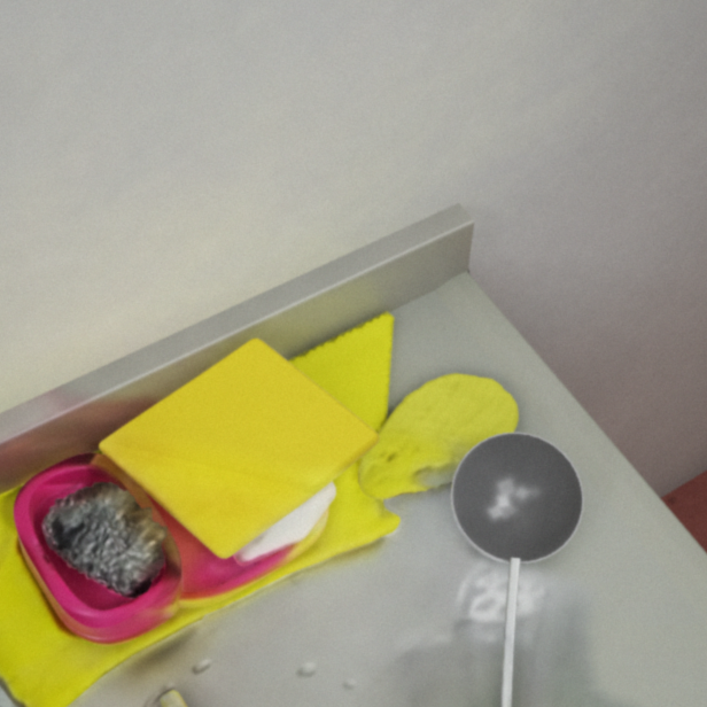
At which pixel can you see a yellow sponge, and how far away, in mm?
(247,439), 738 mm

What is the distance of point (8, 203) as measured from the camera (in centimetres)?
60.8

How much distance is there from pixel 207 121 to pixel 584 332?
0.642 m

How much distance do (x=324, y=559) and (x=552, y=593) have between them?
0.492ft

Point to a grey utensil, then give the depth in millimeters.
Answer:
[527,482], 778 millimeters

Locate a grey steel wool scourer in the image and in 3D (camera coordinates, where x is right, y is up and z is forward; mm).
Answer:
(117,548), at (-144, -118, 705)

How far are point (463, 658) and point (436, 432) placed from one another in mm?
155

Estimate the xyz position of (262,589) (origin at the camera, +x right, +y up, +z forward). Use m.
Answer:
(-0.059, -0.152, 0.745)

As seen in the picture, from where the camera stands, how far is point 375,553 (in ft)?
2.500

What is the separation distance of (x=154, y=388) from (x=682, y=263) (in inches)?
25.36

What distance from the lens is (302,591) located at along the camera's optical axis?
29.34 inches

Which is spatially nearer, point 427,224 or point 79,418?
point 79,418

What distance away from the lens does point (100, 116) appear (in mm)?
598

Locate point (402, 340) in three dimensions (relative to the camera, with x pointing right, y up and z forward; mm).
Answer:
(36, 10, 858)

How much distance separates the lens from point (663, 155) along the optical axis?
0.989m

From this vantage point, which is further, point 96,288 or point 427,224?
point 427,224

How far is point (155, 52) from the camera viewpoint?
0.586 metres

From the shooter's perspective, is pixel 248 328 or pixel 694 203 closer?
pixel 248 328

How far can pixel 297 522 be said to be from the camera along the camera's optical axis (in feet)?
2.451

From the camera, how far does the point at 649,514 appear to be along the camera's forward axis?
2.567ft
